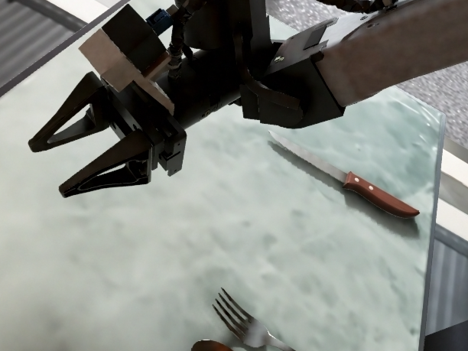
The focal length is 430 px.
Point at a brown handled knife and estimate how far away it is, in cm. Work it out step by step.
Pixel: (382, 196)
Endpoints: (271, 135), (412, 217)
Span in the image = sqrt((412 - 271)**2 + (217 - 135)**2) = 163 px
True span ~ 20.1 cm
Distance = focal length * true span / span in the image = 430 * 20.1 / 163 = 53.0 cm
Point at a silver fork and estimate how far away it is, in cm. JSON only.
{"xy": [257, 328], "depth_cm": 39.7}
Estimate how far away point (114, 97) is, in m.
0.35
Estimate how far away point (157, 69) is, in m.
0.30
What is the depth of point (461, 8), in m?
0.27
